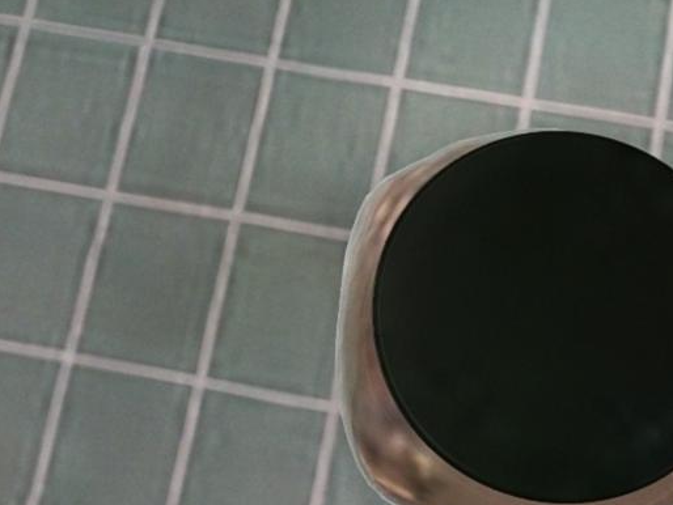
> how far away is the spot at (623, 157) from the camera in this shot
A: 14.6 cm
B: 7.0 cm
C: 10.1 cm
D: 21.1 cm
A
> Camera distance of the spot at (650, 8)?
A: 7.5 cm
B: 24.2 cm
C: 43.6 cm
D: 13.4 cm
B
> I want to know how far the spot at (650, 8) is from the spot at (71, 410).
A: 48.3 cm
B: 20.0 cm
C: 12.9 cm
D: 31.1 cm
B
> Next: the spot at (537, 390) or the spot at (83, 330), which is closer to the camera?
A: the spot at (537, 390)
B: the spot at (83, 330)
A
> Checking: how far is the spot at (258, 77) from my camera right now?
A: 11.9 cm
B: 52.4 cm
C: 25.0 cm
D: 5.7 cm
C
